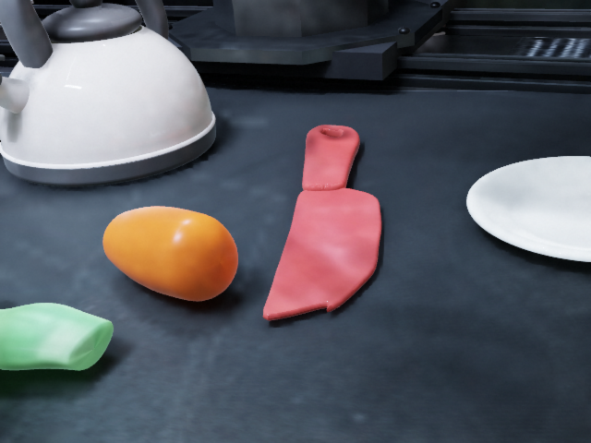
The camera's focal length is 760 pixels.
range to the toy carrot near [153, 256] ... 27 centimeters
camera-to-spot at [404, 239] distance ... 32 centimeters
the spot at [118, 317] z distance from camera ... 28 centimeters
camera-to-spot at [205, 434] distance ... 22 centimeters
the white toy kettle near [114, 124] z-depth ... 39 centimeters
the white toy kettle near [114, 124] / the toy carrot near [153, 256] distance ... 14 centimeters
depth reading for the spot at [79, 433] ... 22 centimeters
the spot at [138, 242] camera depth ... 28 centimeters
